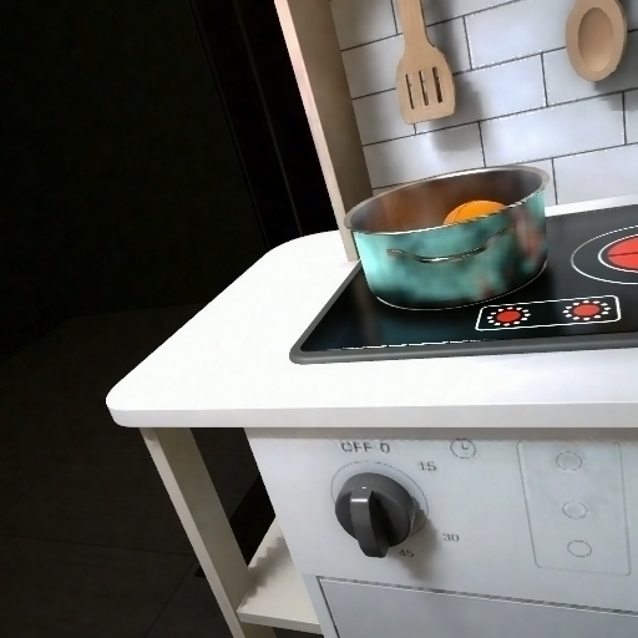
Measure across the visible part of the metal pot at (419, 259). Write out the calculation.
True size ≈ 10.5 cm
Edges: (360, 257), (545, 220)
Size in pixels = √((545 − 360)² + (257 − 220)²) = 189 px
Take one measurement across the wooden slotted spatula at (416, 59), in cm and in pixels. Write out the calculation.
True size ≈ 3.2 cm
Edges: (397, 63), (443, 54)
Size in pixels = √((443 − 397)² + (63 − 54)²) = 47 px
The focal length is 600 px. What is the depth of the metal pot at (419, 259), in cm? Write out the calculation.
Distance = focal length × true size / size in pixels = 600 × 10.5 / 189 = 33.3 cm
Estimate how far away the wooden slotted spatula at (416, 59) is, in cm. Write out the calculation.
Distance = focal length × true size / size in pixels = 600 × 3.2 / 47 = 40.9 cm
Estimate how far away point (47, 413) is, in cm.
173.0
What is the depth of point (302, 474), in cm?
32.5
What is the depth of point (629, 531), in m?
0.269
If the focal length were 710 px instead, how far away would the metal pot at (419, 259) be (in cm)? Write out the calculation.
Distance = focal length × true size / size in pixels = 710 × 10.5 / 189 = 39.4 cm
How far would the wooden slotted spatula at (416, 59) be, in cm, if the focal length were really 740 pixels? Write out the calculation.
Distance = focal length × true size / size in pixels = 740 × 3.2 / 47 = 50.4 cm
